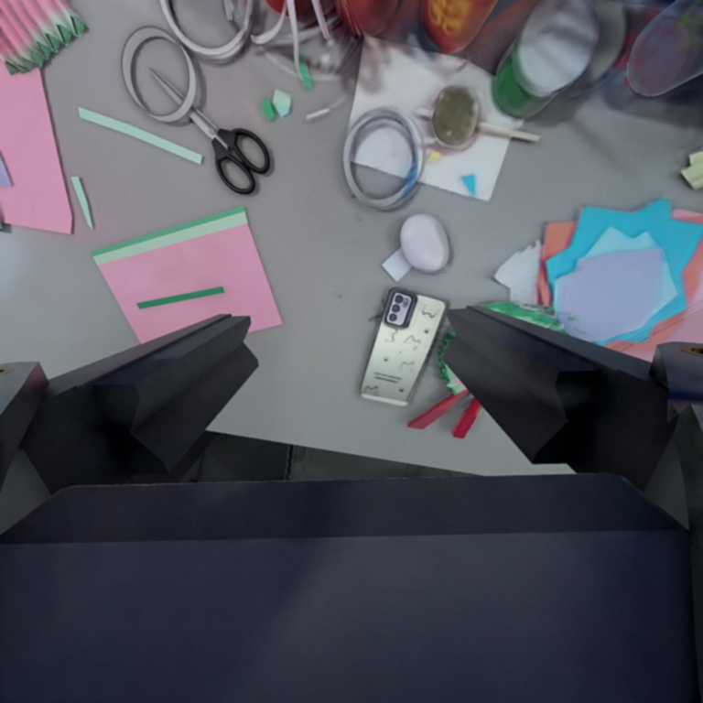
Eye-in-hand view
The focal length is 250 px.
Need depth of the small dish at column 452, row 109 from the camera. Give it in mm. Digits only.
254
Is the surface at column 71, row 395 or is the tape roll at column 134, row 39 the farther one from the camera?
tape roll at column 134, row 39
How much distance separates the camera from the lilac paper sheet at column 620, row 300? Give it in mm. Digits only.
318
Compute the depth of the sky blue paper sheet at column 612, row 243 in camera coordinates. Give it in mm. Digits only.
299
